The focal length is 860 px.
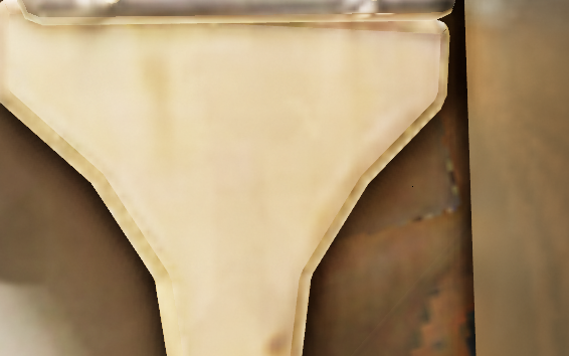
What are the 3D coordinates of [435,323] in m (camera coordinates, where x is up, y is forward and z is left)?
(-0.023, 0.136, -0.024)

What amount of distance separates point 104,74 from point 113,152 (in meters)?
0.010

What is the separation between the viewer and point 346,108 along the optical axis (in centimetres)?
11.9

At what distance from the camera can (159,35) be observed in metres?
0.113

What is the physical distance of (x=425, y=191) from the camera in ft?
0.438

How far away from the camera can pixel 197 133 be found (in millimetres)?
116

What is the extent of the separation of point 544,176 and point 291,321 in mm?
40

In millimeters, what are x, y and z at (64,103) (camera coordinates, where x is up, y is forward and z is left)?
(10, 112, 29)

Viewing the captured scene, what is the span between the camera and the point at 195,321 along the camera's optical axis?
0.119 metres

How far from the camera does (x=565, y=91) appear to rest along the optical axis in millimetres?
98

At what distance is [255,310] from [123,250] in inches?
0.87

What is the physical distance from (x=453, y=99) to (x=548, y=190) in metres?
0.032

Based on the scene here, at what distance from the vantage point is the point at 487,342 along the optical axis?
12.6 cm

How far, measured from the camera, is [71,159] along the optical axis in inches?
4.51

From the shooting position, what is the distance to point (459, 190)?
0.135 meters

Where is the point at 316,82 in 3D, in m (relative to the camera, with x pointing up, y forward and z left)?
(0.013, 0.118, -0.004)
